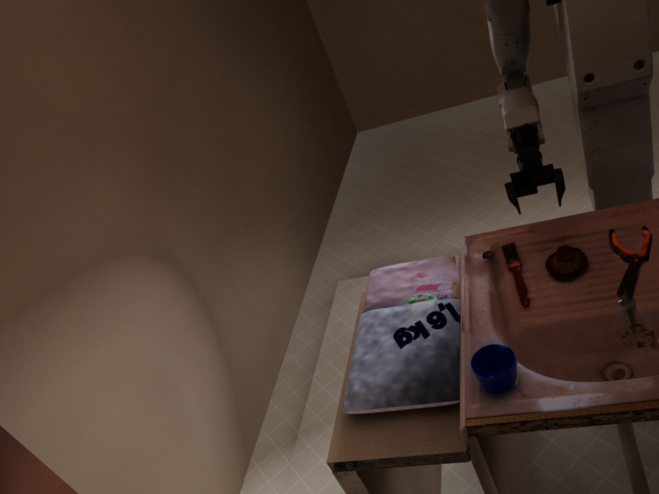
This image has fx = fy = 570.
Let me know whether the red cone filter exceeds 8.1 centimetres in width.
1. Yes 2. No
1

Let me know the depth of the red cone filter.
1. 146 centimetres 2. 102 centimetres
1

